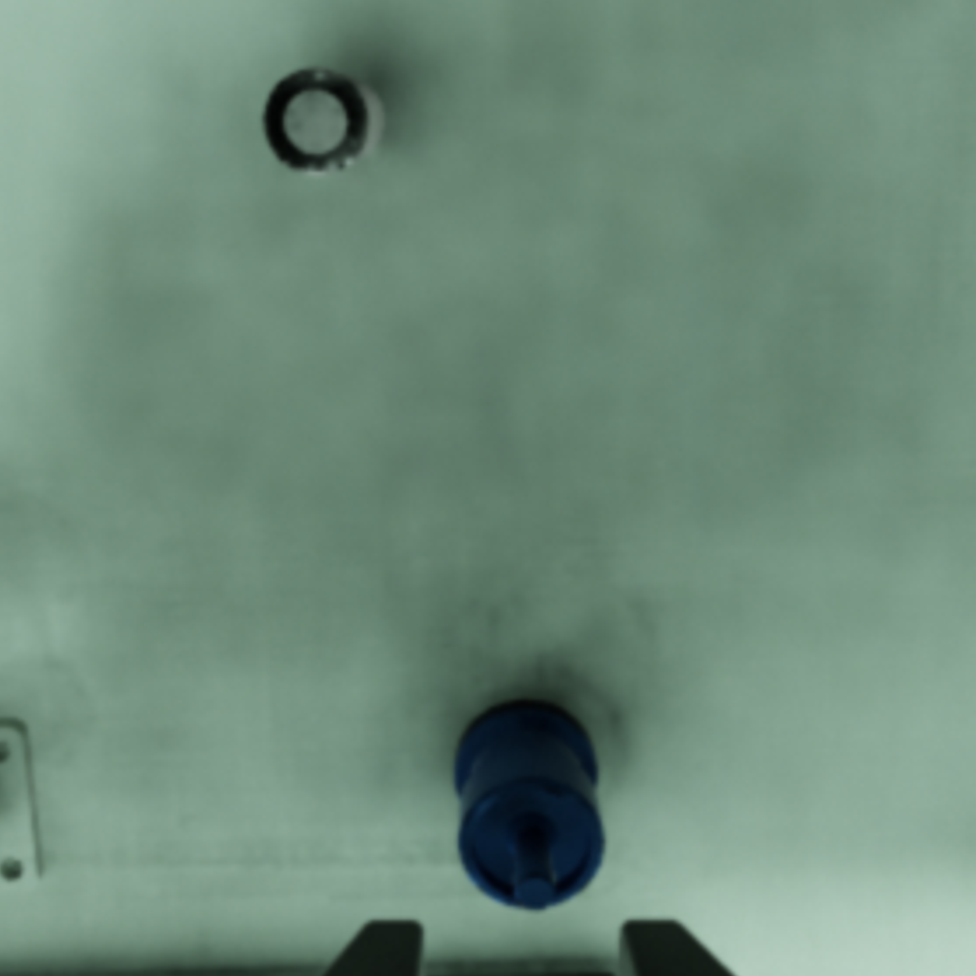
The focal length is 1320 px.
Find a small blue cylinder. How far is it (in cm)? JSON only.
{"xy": [543, 855], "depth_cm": 10.9}
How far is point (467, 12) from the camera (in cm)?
11.3
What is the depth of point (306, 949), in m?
0.132
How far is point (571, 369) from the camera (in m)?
0.119
